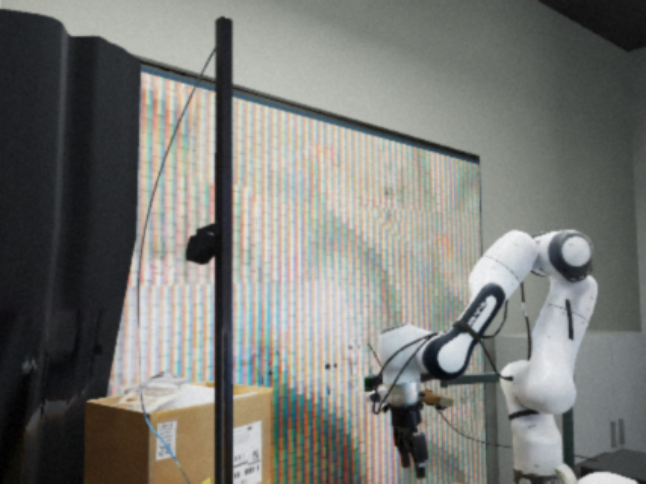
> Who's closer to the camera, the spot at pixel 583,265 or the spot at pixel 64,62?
the spot at pixel 583,265
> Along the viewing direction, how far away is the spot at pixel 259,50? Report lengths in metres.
2.58 m
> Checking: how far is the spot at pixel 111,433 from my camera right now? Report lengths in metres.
1.41 m
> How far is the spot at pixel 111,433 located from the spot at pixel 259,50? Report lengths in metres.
1.73 m
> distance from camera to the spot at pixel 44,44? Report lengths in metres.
1.56 m
